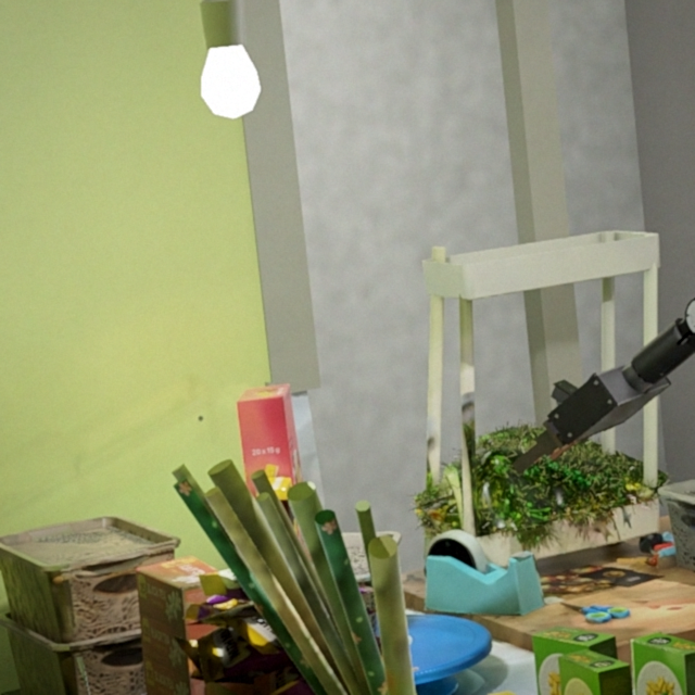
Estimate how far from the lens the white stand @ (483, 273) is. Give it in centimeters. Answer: 354
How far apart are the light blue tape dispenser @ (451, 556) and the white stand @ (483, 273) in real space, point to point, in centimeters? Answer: 39
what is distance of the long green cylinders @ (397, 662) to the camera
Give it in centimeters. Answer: 236
